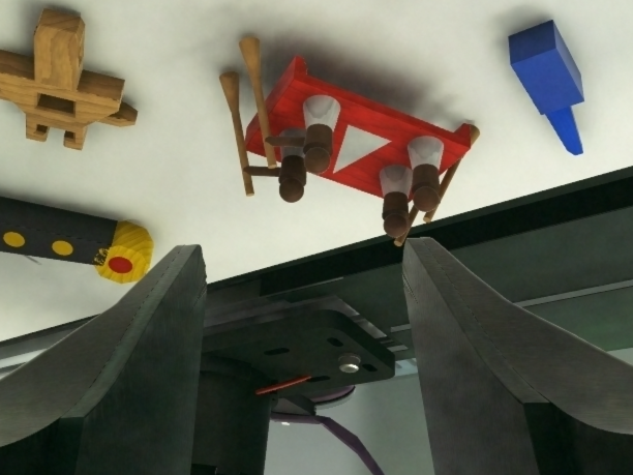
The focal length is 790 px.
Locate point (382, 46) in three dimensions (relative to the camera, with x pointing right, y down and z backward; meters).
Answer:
(0.021, -0.061, -0.254)

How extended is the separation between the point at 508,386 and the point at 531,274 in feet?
0.977

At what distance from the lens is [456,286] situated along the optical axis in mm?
115

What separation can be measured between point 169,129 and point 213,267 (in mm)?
106

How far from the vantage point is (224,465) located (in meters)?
0.402

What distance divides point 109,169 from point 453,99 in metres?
0.142

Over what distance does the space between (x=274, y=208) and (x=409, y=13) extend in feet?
0.397

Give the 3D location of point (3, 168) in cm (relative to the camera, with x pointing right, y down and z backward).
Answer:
(-13.1, -2.9, -32.6)

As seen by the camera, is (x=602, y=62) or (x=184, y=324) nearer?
(x=184, y=324)

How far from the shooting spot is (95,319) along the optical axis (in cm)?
10.0

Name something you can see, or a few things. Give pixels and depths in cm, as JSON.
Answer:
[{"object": "wooden bracket", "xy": [53, 99], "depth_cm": 27.8}, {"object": "crew", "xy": [285, 131], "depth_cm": 25.5}, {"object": "blue block", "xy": [552, 65], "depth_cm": 23.9}]

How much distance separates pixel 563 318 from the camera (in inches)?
15.53

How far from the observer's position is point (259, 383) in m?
0.436

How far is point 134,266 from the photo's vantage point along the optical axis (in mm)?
352

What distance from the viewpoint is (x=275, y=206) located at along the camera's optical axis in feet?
1.106

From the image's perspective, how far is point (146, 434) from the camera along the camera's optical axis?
9.6 cm

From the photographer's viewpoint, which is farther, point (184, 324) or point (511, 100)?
point (511, 100)

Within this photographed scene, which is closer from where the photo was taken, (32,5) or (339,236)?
(32,5)
